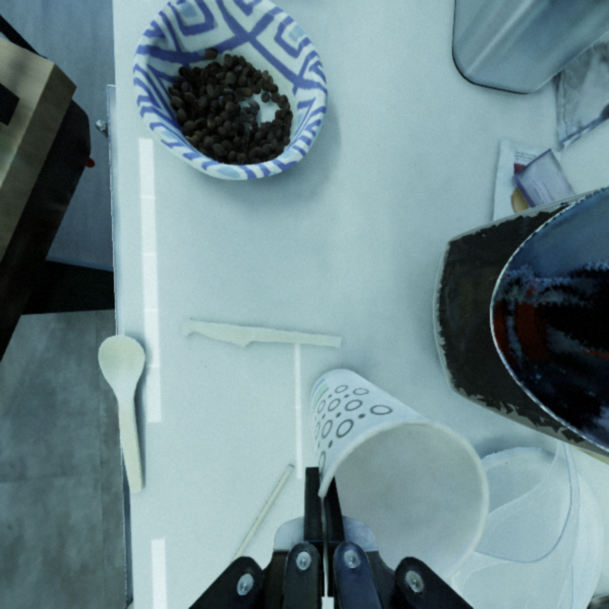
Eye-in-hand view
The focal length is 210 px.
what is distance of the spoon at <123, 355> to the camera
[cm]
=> 19.4
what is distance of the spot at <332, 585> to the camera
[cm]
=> 7.9
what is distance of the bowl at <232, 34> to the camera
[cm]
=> 18.5
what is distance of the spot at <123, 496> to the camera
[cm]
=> 24.6
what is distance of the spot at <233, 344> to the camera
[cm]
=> 20.8
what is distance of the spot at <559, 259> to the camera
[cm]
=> 10.3
